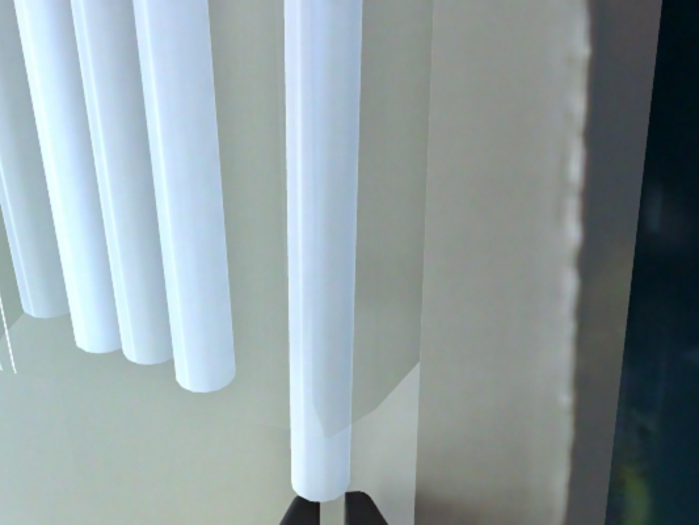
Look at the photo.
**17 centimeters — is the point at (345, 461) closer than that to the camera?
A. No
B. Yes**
B.

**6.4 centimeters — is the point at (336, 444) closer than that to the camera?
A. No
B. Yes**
A.

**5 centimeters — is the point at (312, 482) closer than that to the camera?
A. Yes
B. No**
B.

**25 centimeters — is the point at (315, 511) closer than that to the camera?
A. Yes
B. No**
A.

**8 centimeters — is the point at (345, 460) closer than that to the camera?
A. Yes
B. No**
B.

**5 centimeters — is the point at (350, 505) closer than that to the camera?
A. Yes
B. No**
B.

